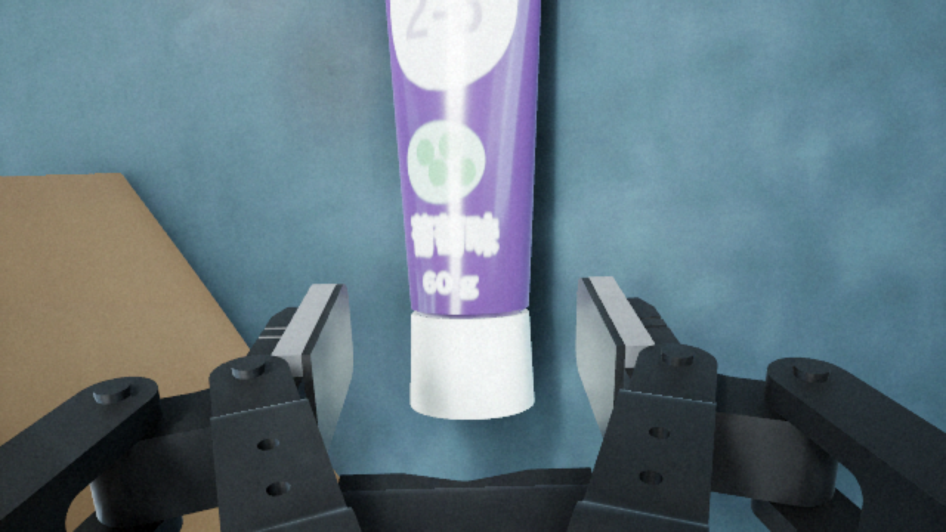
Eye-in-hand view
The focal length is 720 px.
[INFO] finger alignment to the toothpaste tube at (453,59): left by 0 cm, then up by 5 cm
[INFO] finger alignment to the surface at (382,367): left by 3 cm, then down by 4 cm
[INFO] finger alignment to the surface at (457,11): left by 0 cm, then up by 6 cm
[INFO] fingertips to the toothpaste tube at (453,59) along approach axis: 5 cm
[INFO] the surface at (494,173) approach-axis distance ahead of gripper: 4 cm
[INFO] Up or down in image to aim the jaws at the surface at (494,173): up
